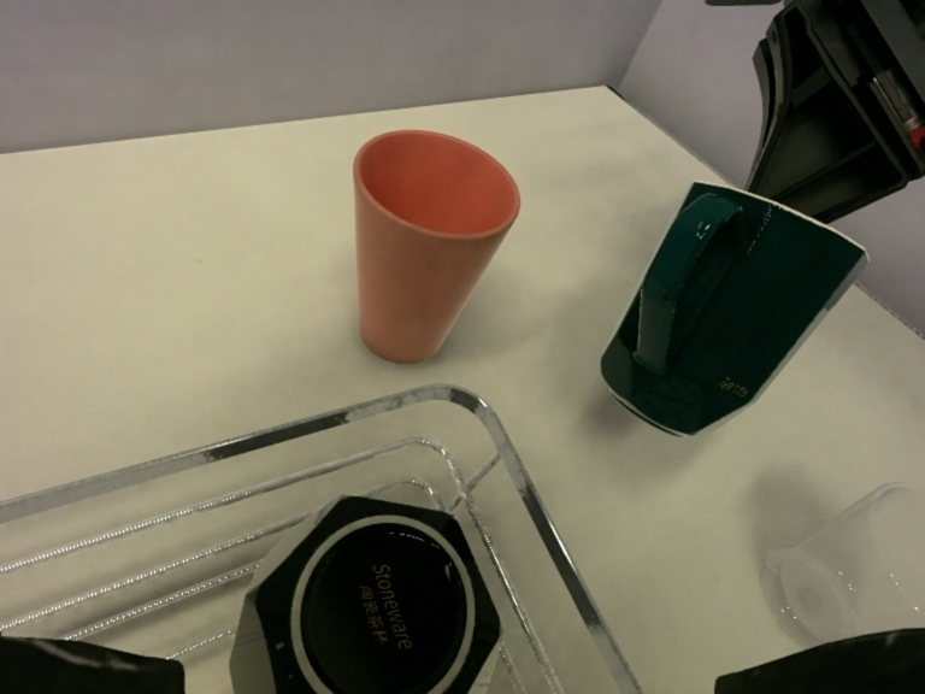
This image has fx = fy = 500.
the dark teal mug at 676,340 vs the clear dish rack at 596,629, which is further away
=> the dark teal mug
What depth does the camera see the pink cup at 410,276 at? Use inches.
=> 10.1 in
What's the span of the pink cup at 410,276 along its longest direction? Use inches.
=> 5.0 in
